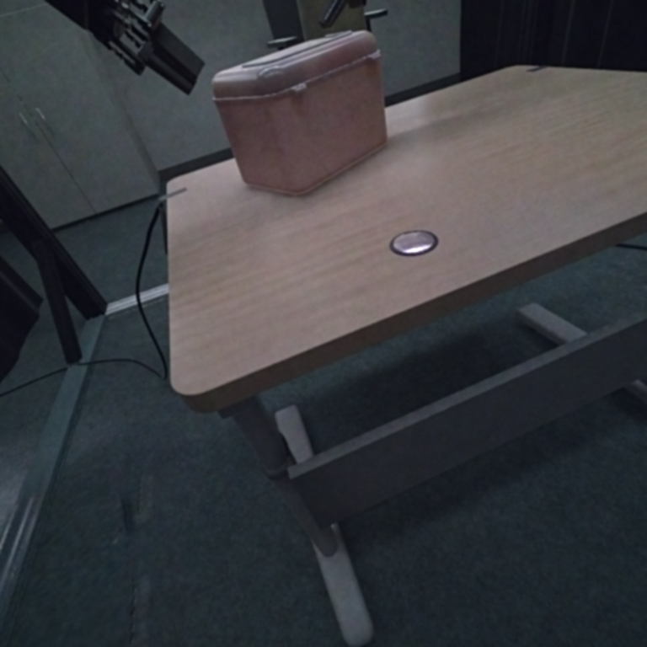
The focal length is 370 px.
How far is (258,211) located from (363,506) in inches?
17.10

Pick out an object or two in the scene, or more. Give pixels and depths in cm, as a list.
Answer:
- grommet cap (410, 243): 35.9 cm
- pink box (281, 105): 44.4 cm

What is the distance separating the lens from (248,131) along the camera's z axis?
501 millimetres

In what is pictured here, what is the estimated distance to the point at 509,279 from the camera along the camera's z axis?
1.035ft

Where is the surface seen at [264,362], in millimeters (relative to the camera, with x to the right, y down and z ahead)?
(-46, 30, 285)

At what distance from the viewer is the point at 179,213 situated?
0.570 meters

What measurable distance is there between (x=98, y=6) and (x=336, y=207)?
324 millimetres

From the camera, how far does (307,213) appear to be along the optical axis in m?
0.470

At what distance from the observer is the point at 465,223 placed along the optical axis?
0.372m

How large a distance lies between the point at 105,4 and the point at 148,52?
0.063m

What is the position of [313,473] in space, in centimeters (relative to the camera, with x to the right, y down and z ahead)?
(-1.1, 16.8, 41.2)

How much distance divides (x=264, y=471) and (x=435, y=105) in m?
0.720

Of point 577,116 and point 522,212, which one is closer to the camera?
point 522,212

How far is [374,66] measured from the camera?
518 mm

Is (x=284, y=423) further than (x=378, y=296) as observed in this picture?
Yes

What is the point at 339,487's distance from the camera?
1.477ft

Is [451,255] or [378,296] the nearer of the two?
[378,296]

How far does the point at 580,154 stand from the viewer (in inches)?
17.00
